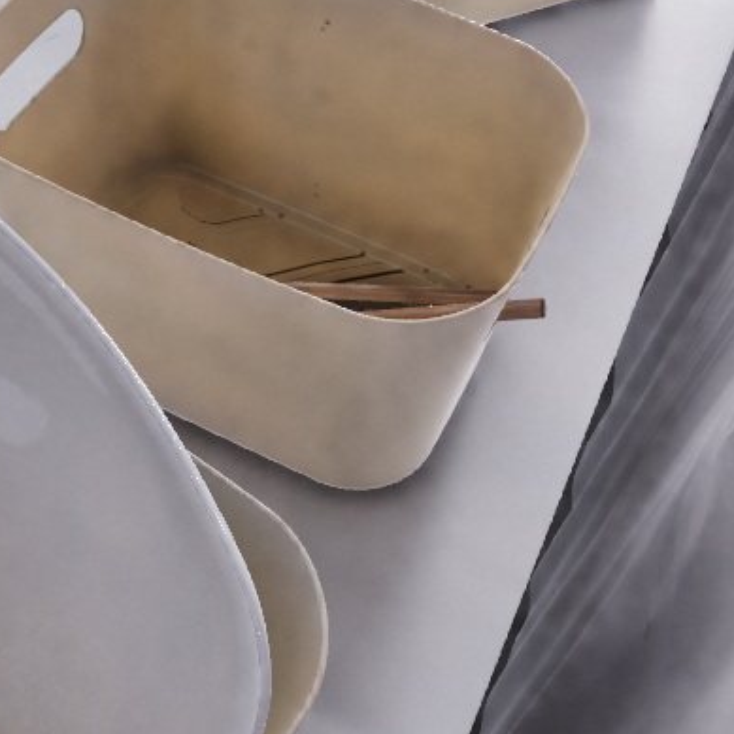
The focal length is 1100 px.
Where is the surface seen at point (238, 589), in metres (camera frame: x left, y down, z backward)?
(0.033, 0.057, -0.276)

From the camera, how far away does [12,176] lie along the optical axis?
424 mm

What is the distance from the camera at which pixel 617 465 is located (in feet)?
3.445

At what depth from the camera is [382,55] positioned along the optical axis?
53.4 centimetres

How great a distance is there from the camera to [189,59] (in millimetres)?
576

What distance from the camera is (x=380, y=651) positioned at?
18.84 inches

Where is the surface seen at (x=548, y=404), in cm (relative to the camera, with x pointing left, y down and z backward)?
(-9.2, 2.0, -57.1)

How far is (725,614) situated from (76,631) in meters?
0.274

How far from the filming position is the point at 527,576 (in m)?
0.511

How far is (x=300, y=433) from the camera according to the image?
1.590 ft

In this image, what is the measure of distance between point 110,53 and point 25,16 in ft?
0.239

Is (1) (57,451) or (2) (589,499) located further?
(2) (589,499)

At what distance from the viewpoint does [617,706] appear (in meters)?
0.573

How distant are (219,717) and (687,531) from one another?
29.9 centimetres

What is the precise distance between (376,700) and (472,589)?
2.80 inches

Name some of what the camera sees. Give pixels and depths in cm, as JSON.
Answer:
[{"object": "cream bin", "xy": [238, 66], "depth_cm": 57.0}, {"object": "white square plate", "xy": [131, 674], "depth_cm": 32.4}]

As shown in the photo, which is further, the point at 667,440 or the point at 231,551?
the point at 667,440
